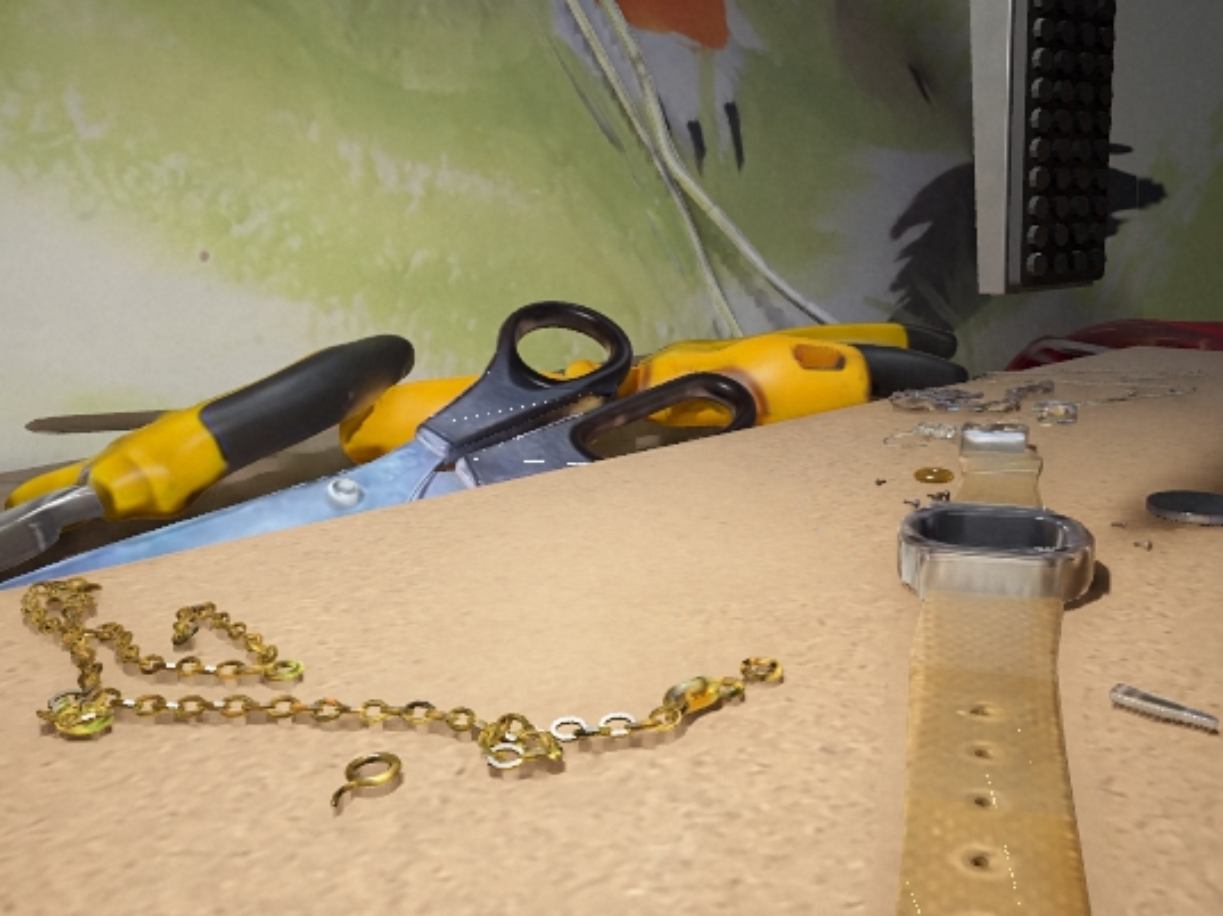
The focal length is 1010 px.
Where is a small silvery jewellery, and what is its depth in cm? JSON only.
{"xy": [1053, 411], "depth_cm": 27.1}
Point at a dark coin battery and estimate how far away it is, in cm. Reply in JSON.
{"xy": [1155, 502], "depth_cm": 18.2}
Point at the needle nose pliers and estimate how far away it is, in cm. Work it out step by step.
Pixel: (272, 424)
Endpoints: (143, 428), (181, 514)
Size in the image = sqrt((181 - 143)**2 + (514 - 428)**2) = 94 px
True size ~ 2.4 cm
Distance = focal length * true size / size in the image = 1010 * 2.4 / 94 = 25.8 cm
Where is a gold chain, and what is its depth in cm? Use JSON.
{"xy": [700, 687], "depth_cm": 11.4}
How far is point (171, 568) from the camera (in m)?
0.172
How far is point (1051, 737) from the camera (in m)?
0.102
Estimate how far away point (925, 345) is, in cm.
37.1
